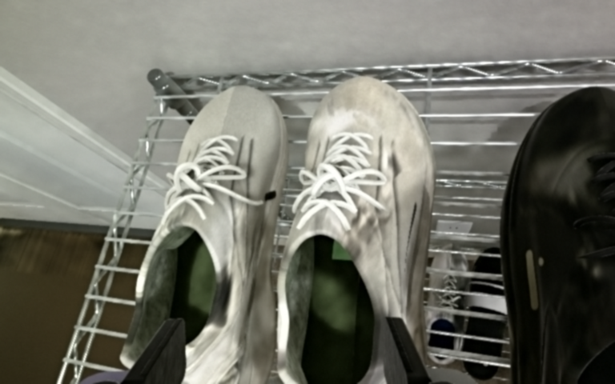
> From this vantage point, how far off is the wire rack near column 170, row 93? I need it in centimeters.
47.7
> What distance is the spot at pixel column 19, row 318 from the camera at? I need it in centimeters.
144.1
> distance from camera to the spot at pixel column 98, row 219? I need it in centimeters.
138.5
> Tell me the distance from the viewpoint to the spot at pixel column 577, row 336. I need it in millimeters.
195
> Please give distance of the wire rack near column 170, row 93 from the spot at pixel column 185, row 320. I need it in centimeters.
29.1
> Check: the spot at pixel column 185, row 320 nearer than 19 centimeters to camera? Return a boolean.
False
